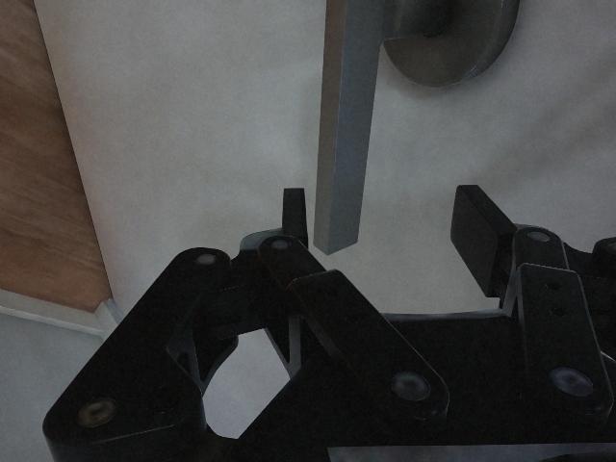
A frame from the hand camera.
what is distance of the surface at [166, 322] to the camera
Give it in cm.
I'd say 9.6 centimeters.
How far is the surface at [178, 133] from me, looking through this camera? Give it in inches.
20.0 inches from the camera.
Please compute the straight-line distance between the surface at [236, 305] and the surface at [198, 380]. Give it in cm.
Looks like 2.1 centimeters.
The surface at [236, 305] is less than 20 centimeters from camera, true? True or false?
true
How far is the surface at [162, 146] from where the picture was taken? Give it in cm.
I'd say 56.1 centimeters.
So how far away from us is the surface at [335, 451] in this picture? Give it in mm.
That's 69 millimeters.
